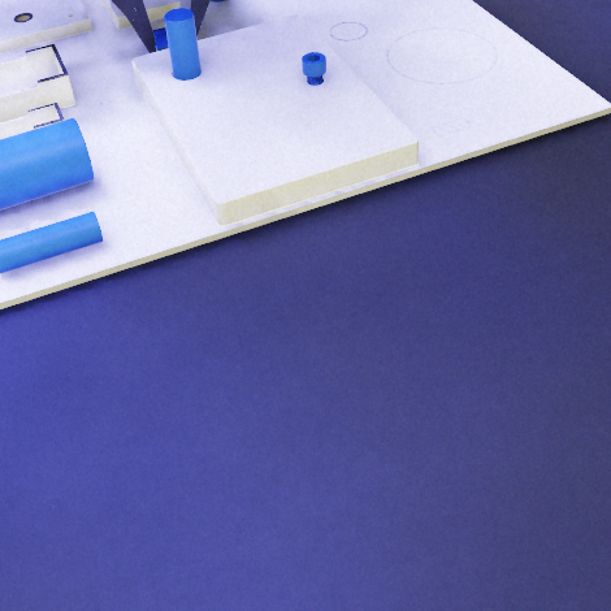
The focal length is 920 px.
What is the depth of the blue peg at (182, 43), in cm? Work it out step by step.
True span: about 3.9 cm
Edge pixels: (177, 9), (188, 80)
Span in pixels = sqrt((188 - 177)^2 + (80 - 9)^2) = 72 px
Depth = focal length * true span / span in pixels = 920 * 3.9 / 72 = 49.8 cm
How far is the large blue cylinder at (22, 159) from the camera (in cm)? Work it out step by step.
True span: about 3.2 cm
Edge pixels: (15, 135), (35, 198)
Span in pixels = sqrt((35 - 15)^2 + (198 - 135)^2) = 66 px
Depth = focal length * true span / span in pixels = 920 * 3.2 / 66 = 44.6 cm
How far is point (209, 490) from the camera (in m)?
0.330
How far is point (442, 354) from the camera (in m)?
0.369
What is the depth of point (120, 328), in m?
0.396
